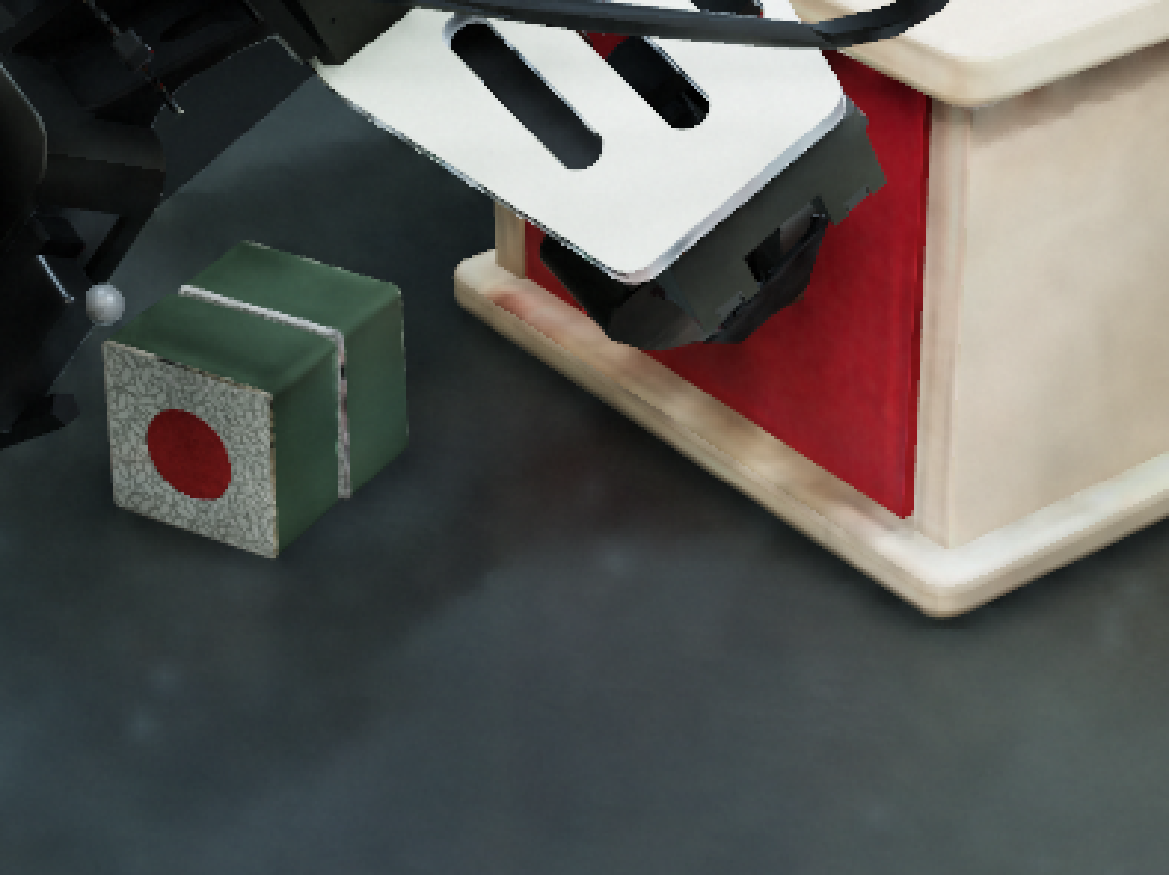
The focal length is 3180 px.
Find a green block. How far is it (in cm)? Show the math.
Position in the image: (226, 440)
Endpoints: (107, 390), (337, 459)
Size in the image = √((337 - 107)² + (459 - 390)²) = 240 px
True size ≈ 4.4 cm
Depth = focal length × true size / size in the image = 3180 × 4.4 / 240 = 58.3 cm
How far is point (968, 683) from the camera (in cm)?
54.1
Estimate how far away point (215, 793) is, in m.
0.522
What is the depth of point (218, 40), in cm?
46.3
